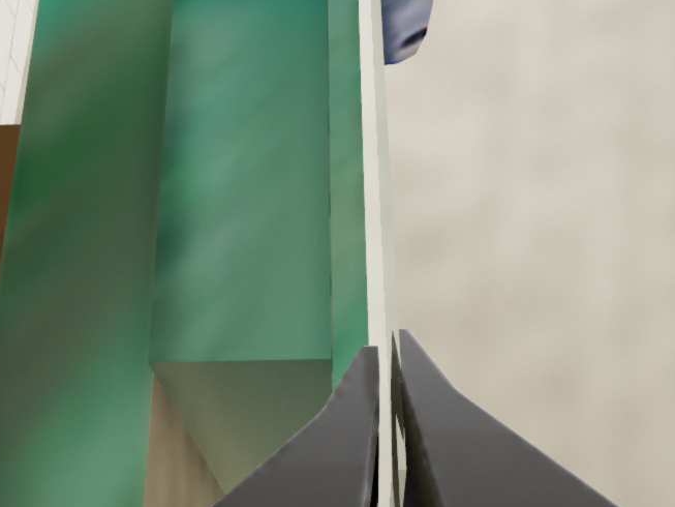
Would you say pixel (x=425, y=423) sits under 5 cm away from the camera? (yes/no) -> No
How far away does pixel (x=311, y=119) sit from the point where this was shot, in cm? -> 27.8 cm
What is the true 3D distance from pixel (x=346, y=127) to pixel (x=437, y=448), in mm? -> 161 mm
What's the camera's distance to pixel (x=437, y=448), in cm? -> 11.3 cm
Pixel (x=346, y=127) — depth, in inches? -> 10.4 in
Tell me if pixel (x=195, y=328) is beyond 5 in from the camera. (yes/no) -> Yes
